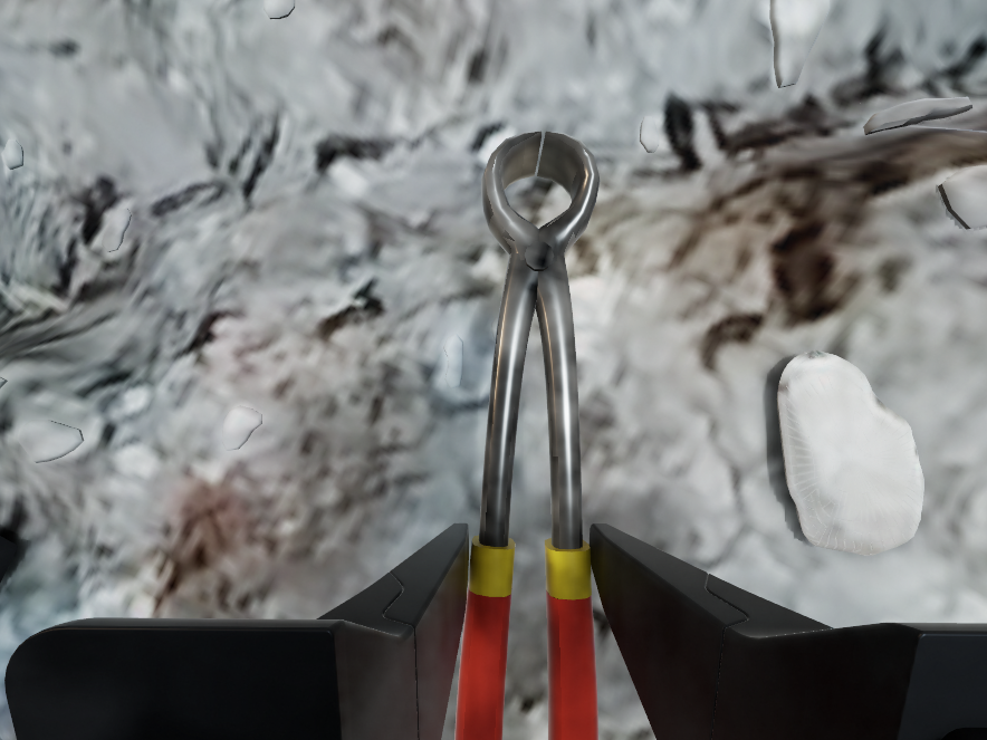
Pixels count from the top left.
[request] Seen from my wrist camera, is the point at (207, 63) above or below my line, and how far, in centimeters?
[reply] 16.9 up
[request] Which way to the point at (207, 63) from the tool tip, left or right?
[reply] left
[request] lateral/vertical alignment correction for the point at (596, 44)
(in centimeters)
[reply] 3.5 to the right, 17.5 up
